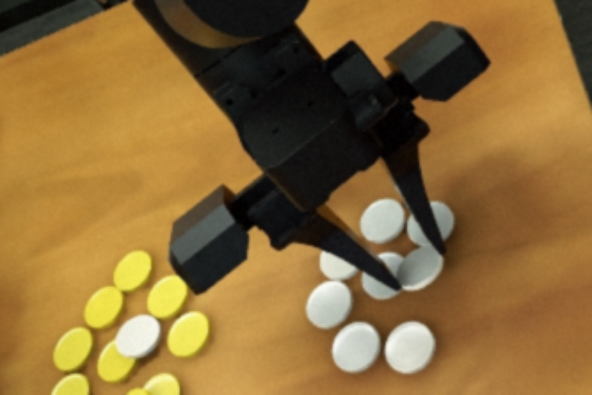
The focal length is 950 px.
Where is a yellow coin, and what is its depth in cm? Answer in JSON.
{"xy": [191, 342], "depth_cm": 57.0}
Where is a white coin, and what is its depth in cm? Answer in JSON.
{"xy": [418, 269], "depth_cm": 52.0}
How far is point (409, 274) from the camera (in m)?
0.521
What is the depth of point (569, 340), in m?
0.490
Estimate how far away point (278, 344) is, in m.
0.552
